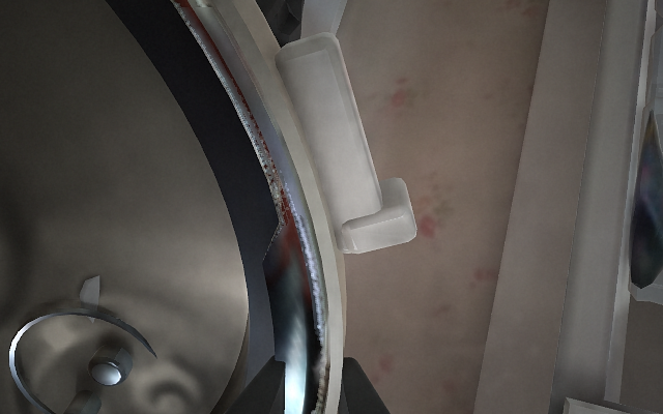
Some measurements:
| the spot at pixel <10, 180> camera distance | 13.4 cm. |
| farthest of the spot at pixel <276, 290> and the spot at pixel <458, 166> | The spot at pixel <458, 166>. |
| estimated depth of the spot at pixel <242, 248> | 10.7 cm. |
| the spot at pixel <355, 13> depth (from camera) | 80.6 cm. |
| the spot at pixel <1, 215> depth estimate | 13.9 cm. |
